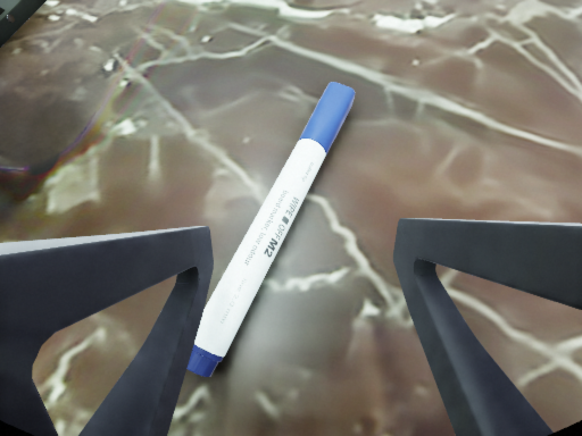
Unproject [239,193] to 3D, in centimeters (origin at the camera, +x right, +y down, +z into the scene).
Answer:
(-2.6, -1.2, 14.8)

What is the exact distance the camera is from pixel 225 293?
114 millimetres

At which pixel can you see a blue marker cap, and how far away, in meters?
(334,93), 0.153 meters

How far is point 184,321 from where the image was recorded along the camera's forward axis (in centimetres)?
7.1

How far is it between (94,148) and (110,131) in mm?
13

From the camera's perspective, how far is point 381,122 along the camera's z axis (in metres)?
0.167

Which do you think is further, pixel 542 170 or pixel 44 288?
pixel 542 170

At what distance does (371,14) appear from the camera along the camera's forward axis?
202 millimetres

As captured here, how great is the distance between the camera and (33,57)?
0.180 m

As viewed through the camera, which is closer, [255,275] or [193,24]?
[255,275]

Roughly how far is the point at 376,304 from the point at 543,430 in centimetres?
7.6

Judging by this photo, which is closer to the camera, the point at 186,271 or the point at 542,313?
the point at 186,271

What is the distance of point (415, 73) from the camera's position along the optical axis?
18.2 centimetres

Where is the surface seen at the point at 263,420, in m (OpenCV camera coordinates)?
(-0.010, 0.076, 0.111)

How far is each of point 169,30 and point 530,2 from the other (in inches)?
9.88

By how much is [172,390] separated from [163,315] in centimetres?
1.7

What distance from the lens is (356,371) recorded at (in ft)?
0.388

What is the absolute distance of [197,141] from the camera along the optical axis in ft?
0.522
